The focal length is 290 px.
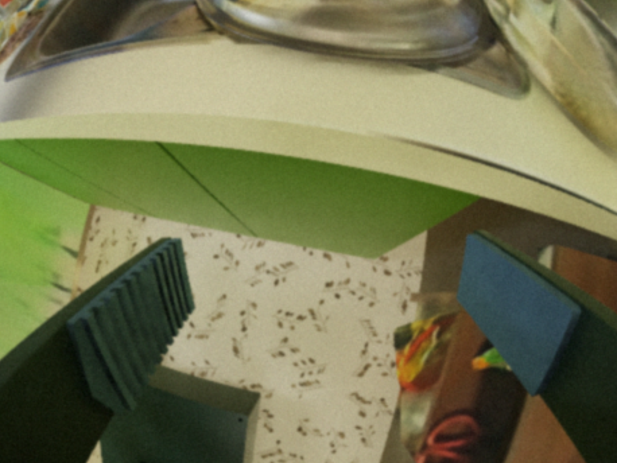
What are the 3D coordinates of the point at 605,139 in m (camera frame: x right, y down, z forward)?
(0.290, -0.093, 0.169)

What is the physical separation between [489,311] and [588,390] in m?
0.036

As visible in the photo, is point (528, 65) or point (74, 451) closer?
point (74, 451)

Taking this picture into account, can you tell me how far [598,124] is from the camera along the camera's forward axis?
16.1 centimetres

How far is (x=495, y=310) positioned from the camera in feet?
0.203

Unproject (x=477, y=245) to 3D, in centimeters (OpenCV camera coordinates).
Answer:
(4.7, 0.4, 7.2)

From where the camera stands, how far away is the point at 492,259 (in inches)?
2.54

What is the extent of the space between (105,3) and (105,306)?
66.7 centimetres

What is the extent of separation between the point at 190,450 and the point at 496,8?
3.590ft

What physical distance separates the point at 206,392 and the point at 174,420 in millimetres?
136

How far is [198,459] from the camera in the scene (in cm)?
62.2

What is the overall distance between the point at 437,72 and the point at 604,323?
0.225 m

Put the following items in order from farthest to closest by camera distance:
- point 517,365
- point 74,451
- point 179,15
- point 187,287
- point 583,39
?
point 179,15
point 583,39
point 187,287
point 517,365
point 74,451

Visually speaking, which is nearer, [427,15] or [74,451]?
[74,451]

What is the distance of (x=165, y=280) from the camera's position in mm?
72

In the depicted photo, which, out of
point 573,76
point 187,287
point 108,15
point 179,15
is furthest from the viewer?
point 108,15

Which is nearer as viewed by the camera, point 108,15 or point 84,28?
point 84,28

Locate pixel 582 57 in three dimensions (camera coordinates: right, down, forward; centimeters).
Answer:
(22.1, -14.4, 13.0)

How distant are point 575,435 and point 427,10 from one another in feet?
0.913

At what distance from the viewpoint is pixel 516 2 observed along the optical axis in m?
0.156

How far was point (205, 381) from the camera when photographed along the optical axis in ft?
2.714

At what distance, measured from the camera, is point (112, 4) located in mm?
367

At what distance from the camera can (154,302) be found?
0.064 meters
